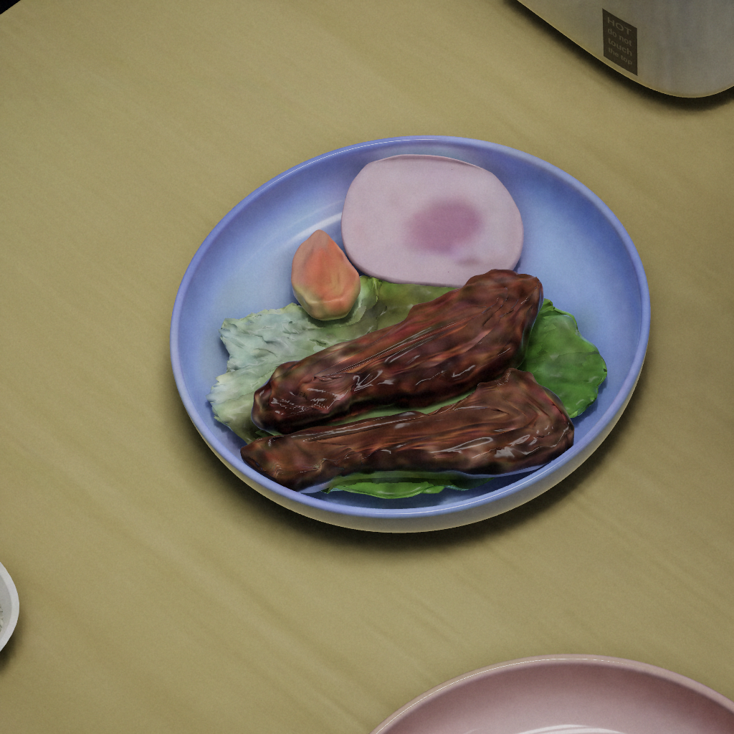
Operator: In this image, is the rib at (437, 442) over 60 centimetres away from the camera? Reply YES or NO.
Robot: YES
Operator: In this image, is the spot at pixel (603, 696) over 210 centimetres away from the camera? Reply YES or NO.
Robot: NO
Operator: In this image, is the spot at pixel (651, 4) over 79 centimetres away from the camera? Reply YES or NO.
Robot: YES
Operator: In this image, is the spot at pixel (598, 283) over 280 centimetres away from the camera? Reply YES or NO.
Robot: NO
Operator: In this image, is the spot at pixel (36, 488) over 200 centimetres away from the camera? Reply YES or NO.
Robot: NO
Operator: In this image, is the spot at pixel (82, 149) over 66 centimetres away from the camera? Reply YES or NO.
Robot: YES
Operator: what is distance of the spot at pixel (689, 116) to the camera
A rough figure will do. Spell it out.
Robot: One hundred twenty-nine centimetres
